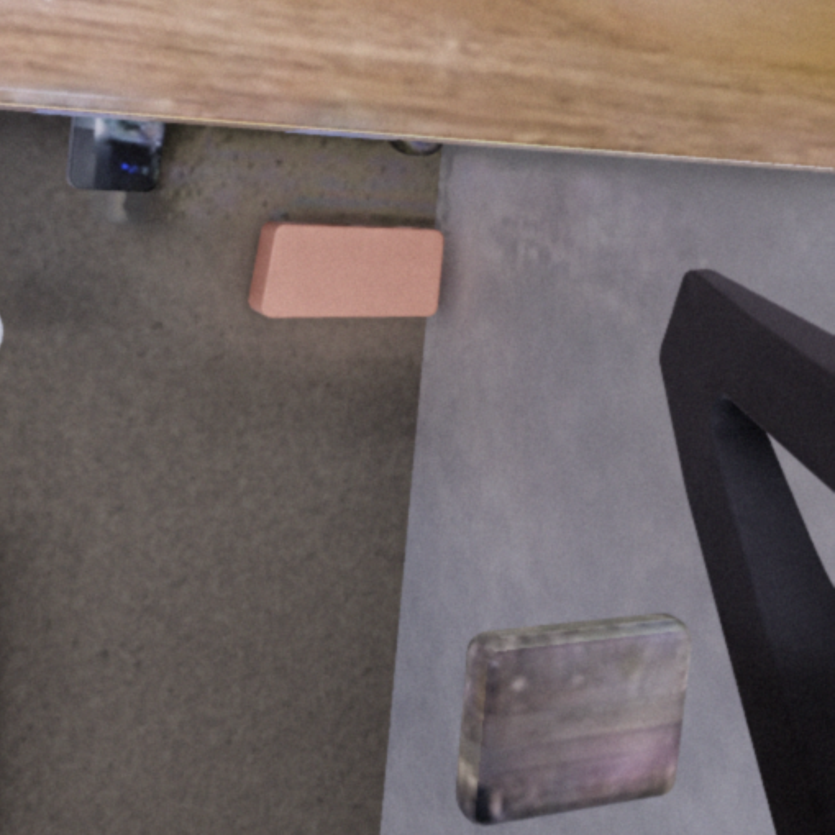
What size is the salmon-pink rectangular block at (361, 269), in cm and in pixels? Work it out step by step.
Actual span ≈ 21.4 cm
Edges: (254, 269), (440, 269)
Apparent span = 440 - 254 = 186 px
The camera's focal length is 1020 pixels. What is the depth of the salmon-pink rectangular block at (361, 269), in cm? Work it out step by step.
Distance from the camera = focal length · actual span / apparent span = 1020 · 21.4 / 186 = 117.4 cm
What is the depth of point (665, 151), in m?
0.296
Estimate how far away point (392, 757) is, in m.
1.309
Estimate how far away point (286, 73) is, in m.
0.257
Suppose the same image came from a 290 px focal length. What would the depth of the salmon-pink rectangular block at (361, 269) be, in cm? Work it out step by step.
Distance from the camera = focal length · actual span / apparent span = 290 · 21.4 / 186 = 33.4 cm
